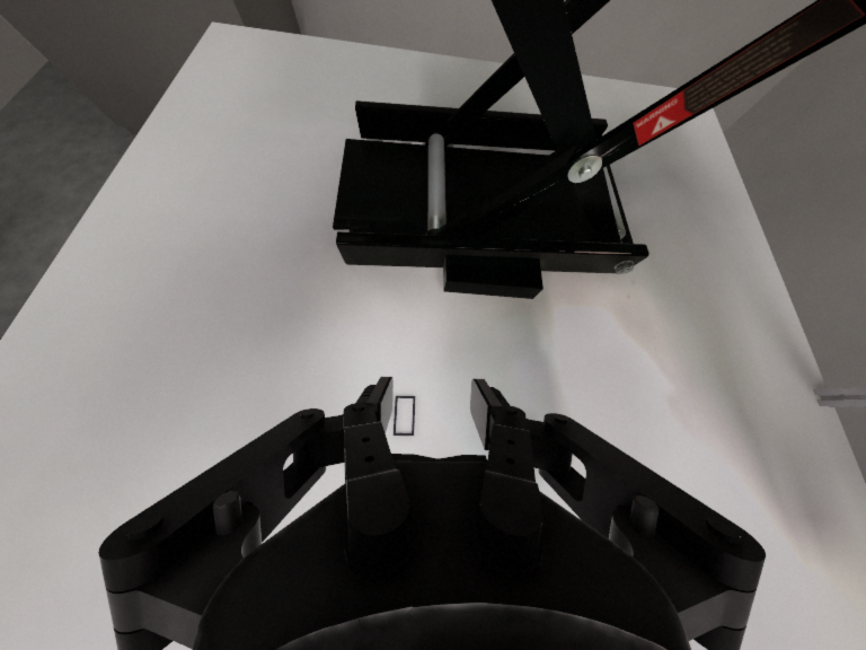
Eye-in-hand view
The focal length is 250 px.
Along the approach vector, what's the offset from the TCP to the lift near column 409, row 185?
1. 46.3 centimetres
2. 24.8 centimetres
2. 24.8 centimetres
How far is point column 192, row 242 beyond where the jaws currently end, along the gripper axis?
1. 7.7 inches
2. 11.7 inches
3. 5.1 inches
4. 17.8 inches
1. 7.7 inches
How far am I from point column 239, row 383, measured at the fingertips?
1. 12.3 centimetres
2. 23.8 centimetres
2. 23.8 centimetres
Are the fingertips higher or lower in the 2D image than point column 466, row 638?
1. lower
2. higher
2. higher
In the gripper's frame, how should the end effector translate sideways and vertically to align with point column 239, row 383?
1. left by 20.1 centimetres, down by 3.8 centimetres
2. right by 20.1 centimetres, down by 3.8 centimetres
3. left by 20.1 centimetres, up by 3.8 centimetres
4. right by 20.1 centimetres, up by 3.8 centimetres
1. left by 20.1 centimetres, down by 3.8 centimetres
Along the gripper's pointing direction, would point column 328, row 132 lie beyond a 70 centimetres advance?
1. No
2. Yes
1. No
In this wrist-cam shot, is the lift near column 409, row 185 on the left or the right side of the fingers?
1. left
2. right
1. left
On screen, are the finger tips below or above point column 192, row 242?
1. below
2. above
1. below
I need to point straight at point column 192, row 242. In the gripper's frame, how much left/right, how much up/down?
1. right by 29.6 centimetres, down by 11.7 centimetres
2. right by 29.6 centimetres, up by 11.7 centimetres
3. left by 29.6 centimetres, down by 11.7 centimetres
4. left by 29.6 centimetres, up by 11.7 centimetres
4. left by 29.6 centimetres, up by 11.7 centimetres
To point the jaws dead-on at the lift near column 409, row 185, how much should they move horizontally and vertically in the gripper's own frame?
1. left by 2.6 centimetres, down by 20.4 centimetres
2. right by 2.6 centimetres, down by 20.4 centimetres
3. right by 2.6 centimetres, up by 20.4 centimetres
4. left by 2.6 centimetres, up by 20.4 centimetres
4. left by 2.6 centimetres, up by 20.4 centimetres
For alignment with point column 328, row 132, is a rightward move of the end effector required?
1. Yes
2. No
2. No
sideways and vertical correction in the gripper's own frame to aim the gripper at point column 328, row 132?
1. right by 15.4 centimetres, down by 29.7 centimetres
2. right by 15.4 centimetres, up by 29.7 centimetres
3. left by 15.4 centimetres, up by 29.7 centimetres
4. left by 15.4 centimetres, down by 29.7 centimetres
3. left by 15.4 centimetres, up by 29.7 centimetres
